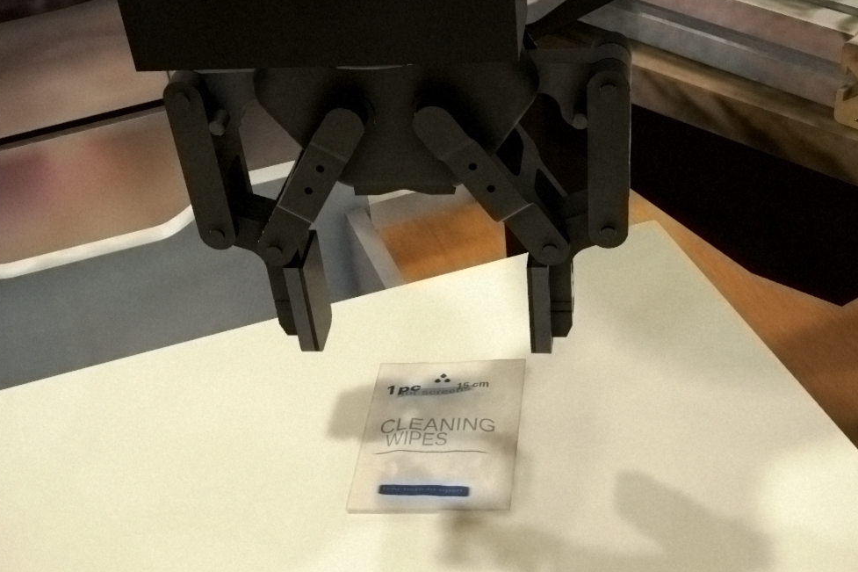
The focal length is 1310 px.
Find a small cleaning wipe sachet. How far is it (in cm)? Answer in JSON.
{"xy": [426, 409], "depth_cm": 48.6}
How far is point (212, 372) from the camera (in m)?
0.520
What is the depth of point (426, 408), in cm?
48.7
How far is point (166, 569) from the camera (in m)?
0.440
